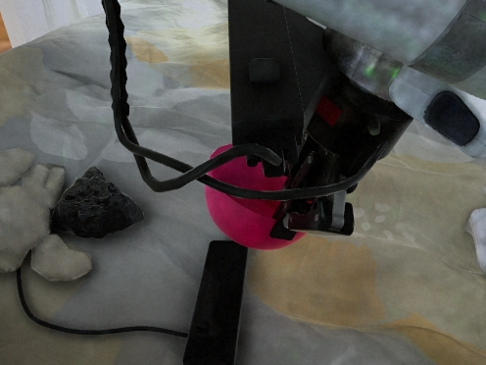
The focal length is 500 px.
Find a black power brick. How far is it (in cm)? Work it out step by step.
Position in the image: (220, 267)
Endpoints: (196, 301), (241, 306)
Size in pixels = sqrt((241 - 196)^2 + (306 - 301)^2) = 45 px
Real size ≈ 4.5 cm
Distance from the camera = focal length * real size / size in pixels = 500 * 4.5 / 45 = 50.0 cm
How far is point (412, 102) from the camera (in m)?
0.283
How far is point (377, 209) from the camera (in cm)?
64.9
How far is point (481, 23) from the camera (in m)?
0.162
